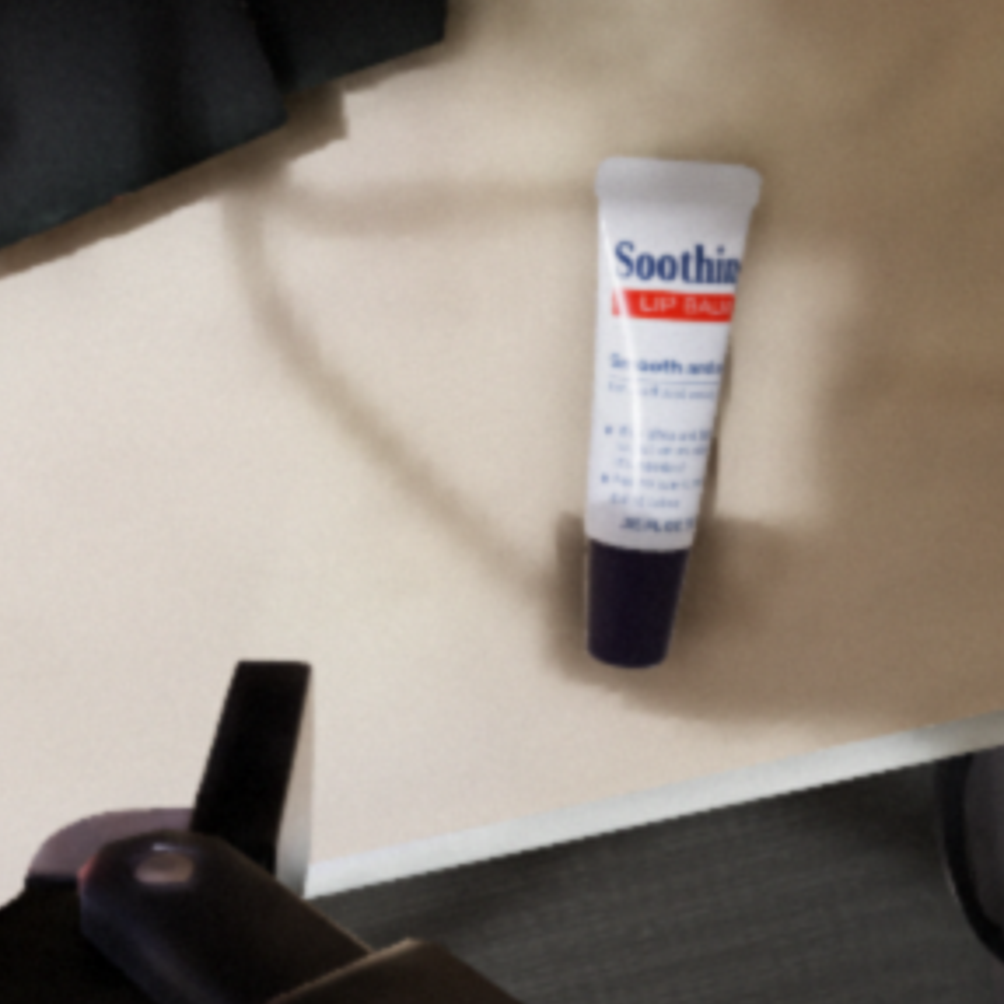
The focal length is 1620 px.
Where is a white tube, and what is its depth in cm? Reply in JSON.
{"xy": [655, 467], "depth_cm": 26.8}
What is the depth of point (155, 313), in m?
0.278
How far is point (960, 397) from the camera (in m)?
0.279
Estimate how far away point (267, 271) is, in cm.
27.5
